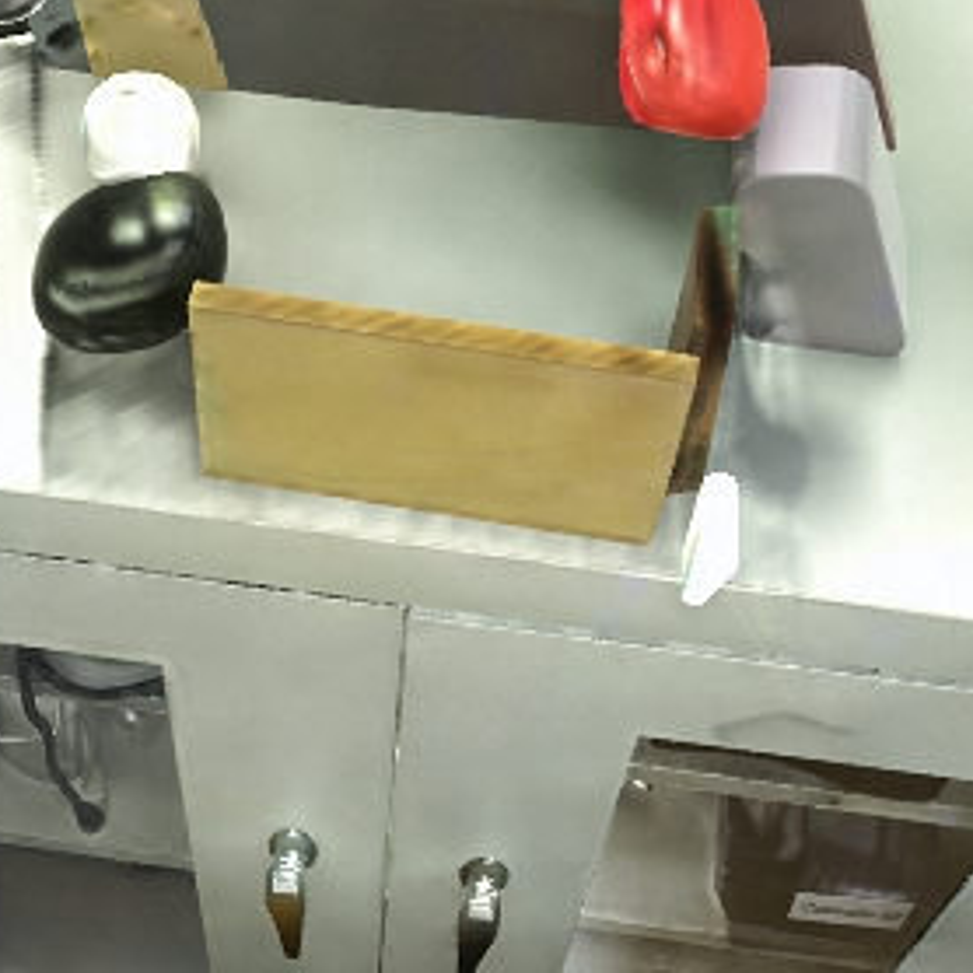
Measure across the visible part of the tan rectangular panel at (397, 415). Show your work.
Real span ~ 21.7 cm
Endpoints: (199, 444), (723, 369)
Span in the image = sqrt((723 - 199)**2 + (444 - 369)**2) = 529 px
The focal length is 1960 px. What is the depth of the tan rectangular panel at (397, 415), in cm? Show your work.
Distance = focal length * real span / span in the image = 1960 * 21.7 / 529 = 80.4 cm
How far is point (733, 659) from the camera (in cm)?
86.9
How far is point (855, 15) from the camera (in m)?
0.855
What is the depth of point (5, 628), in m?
0.952
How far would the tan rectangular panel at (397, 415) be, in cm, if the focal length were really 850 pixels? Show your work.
Distance = focal length * real span / span in the image = 850 * 21.7 / 529 = 34.9 cm
